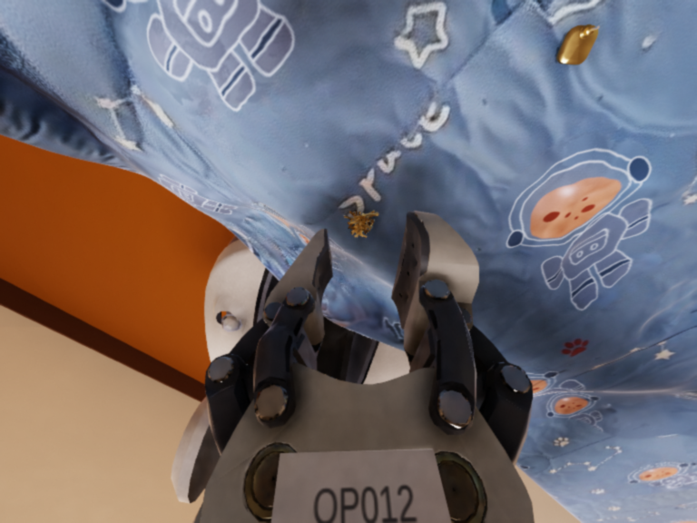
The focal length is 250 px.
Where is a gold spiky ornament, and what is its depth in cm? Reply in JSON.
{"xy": [357, 221], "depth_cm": 14.8}
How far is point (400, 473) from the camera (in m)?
0.054
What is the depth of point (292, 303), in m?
0.083
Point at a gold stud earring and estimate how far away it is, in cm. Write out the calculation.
Position in the image: (576, 42)
Edges: (564, 37), (590, 50)
Apparent size = sqrt((590 - 564)^2 + (50 - 37)^2) = 29 px
True size ≈ 1.3 cm
Depth = focal length * true size / apparent size = 250 * 1.3 / 29 = 11.2 cm
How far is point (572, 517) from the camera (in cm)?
104.6
